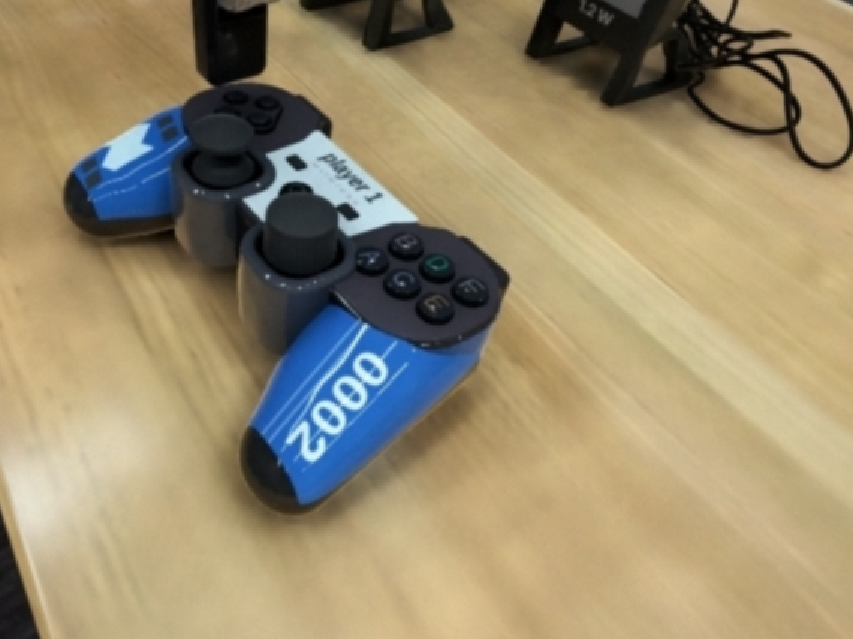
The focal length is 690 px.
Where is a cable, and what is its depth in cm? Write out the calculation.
Pixel: (801, 154)
Edge pixels: (775, 49), (844, 161)
Size in the image = sqrt((844 - 775)^2 + (161 - 49)^2) = 132 px
True size: about 6.6 cm
Distance from the camera = focal length * true size / size in the image = 690 * 6.6 / 132 = 34.5 cm
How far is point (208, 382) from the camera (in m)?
0.209
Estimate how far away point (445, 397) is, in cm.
18.6
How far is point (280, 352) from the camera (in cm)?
19.8
